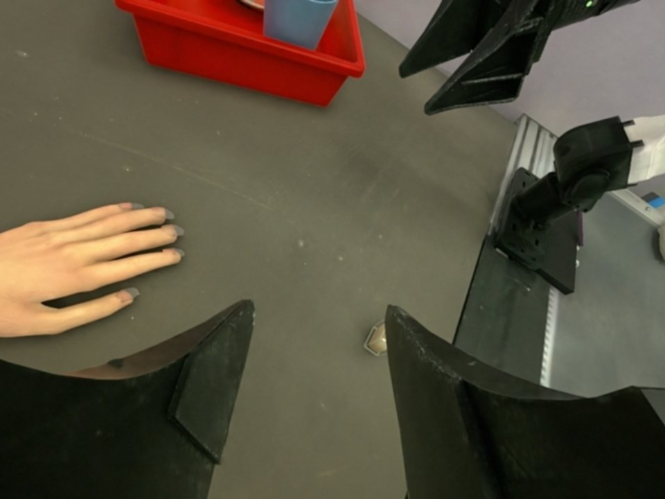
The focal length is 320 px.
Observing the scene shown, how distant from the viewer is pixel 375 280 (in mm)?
376

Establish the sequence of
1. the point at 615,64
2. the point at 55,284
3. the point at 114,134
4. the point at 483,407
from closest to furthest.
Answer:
1. the point at 483,407
2. the point at 55,284
3. the point at 114,134
4. the point at 615,64

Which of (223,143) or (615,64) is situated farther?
(615,64)

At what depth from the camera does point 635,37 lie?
1.796 ft

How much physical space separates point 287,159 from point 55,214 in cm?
25.0

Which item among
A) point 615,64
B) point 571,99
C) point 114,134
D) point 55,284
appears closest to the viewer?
point 55,284

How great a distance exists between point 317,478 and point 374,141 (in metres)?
0.429

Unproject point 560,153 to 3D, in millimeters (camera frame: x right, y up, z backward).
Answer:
(295, 125, -423)

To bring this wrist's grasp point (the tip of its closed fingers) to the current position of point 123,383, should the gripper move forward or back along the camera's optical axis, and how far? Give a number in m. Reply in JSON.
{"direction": "back", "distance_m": 0.083}

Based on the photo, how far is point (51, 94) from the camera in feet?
1.107

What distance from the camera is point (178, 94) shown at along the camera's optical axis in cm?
39.9

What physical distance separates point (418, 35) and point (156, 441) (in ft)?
2.698

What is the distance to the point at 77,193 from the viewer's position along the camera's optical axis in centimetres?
30.1

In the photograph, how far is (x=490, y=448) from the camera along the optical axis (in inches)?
2.46

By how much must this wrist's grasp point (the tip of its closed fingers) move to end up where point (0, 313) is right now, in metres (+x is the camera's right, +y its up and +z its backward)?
(-0.222, -0.023, -0.071)

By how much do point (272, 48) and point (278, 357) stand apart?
1.157 ft

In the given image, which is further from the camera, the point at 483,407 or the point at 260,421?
the point at 260,421

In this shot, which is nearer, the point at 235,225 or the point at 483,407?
the point at 483,407

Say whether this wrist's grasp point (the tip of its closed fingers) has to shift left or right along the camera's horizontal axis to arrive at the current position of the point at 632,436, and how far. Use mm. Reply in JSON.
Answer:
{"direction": "right", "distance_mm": 37}

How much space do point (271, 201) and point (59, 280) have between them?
21.2cm

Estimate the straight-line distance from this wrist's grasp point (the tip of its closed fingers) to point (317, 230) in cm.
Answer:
24.4

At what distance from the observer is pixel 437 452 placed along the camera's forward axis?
81 millimetres

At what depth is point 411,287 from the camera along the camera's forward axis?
1.276ft

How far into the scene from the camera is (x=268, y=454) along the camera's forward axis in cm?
26.1

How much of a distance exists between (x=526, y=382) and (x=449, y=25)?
0.345 meters

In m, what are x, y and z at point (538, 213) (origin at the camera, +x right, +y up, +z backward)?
(0.297, 0.052, -0.472)

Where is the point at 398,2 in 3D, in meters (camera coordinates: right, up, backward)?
(0.134, 0.509, -0.660)
